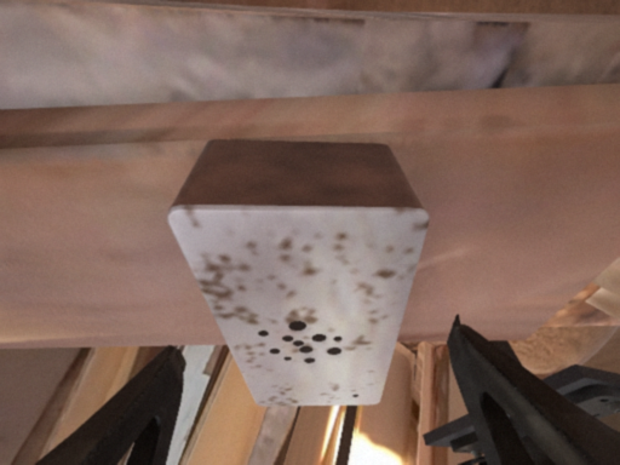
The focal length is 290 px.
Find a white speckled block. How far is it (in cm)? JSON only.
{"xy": [281, 308], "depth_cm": 8.7}
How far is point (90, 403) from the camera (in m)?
0.469
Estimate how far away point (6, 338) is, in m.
0.159
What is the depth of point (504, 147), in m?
0.094
